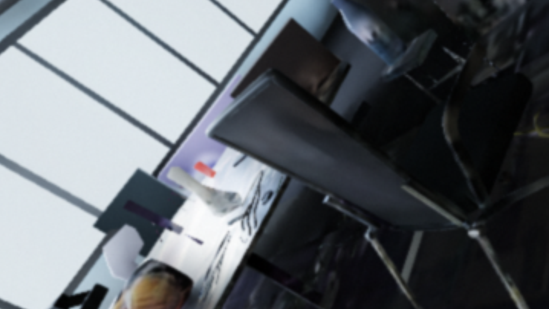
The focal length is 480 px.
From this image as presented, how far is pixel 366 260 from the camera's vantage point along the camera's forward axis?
2.219 meters

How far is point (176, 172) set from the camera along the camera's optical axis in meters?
2.393

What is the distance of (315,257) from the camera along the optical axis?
9.052 feet

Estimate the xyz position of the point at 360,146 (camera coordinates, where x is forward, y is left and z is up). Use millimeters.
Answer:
(976, -181, 17)

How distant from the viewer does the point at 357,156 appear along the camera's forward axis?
1032 mm

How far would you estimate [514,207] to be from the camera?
5.005 ft

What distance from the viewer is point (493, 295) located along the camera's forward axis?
1363mm

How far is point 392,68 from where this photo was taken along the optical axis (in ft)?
6.930

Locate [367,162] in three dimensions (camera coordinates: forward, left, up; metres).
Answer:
(1.035, -0.210, -0.019)

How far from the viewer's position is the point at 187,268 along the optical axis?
2532 mm

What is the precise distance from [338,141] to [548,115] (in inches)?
45.01

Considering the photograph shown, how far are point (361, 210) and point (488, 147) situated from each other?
0.416 metres

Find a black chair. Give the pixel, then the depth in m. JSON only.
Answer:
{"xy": [467, 136], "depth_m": 1.180}
